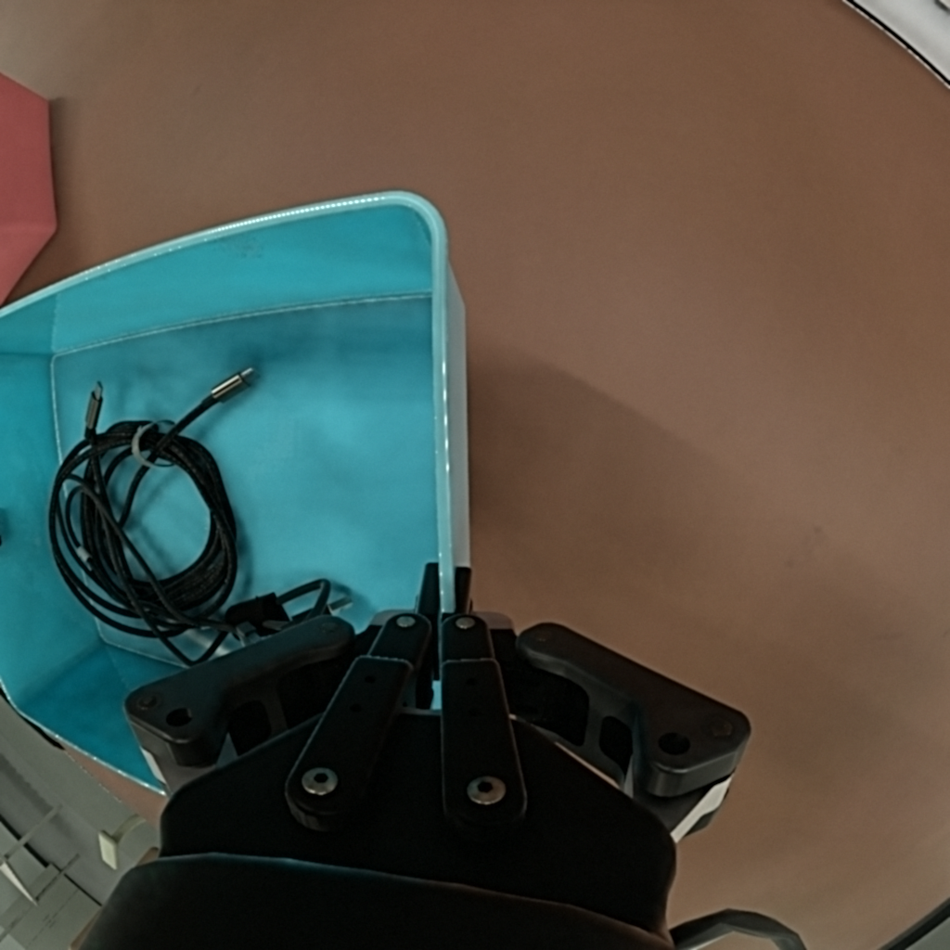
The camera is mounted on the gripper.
1. What lateral correction lines the TCP up with the black cable seen at 256,612?
From here, 0.109 m left.
2. Checking: how far is the black cable seen at 256,612 from my camera right now?
It's roughly 0.238 m from the lens.
